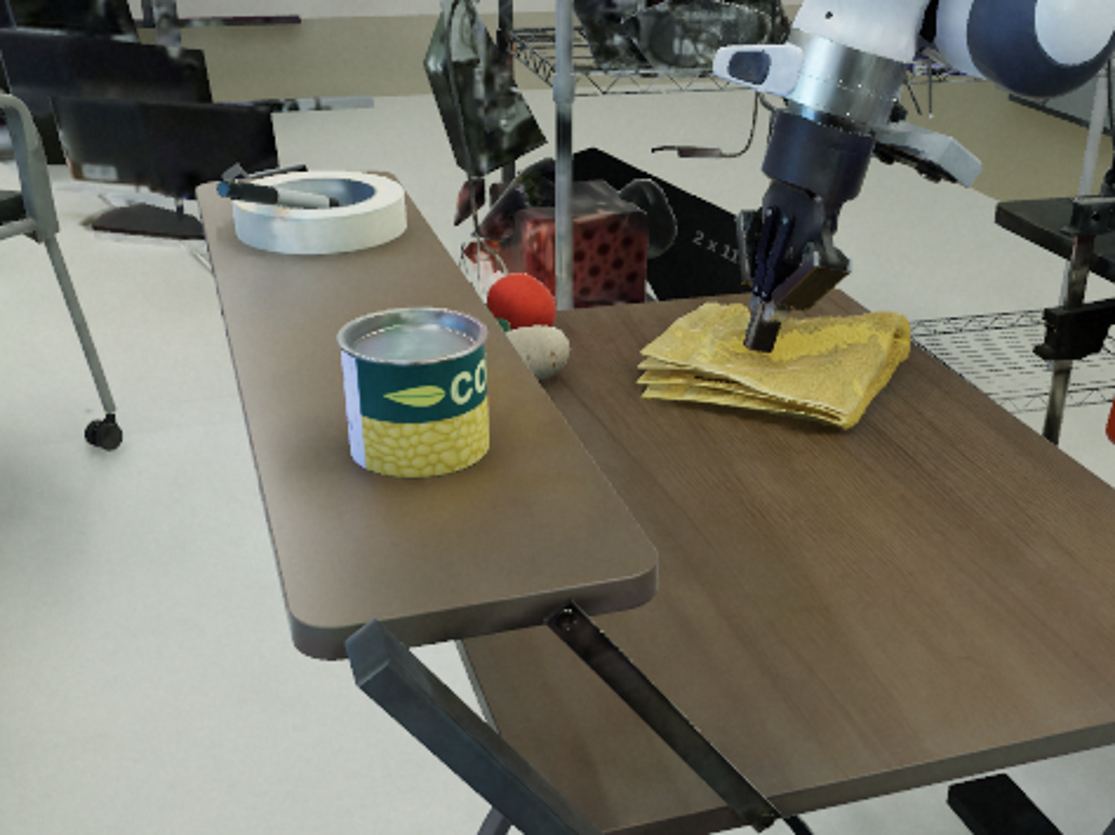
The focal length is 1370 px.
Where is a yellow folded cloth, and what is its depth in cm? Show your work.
Location: (815, 377)
Opposite edges: (647, 359), (895, 370)
Size in the image = sqrt((895 - 647)^2 + (370 - 359)^2) = 248 px
Physical size ≈ 19.2 cm
Distance = focal length * physical size / size in the image = 1370 * 19.2 / 248 = 106.1 cm
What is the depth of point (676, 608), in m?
0.757
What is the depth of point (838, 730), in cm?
66.5
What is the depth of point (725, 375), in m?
1.003
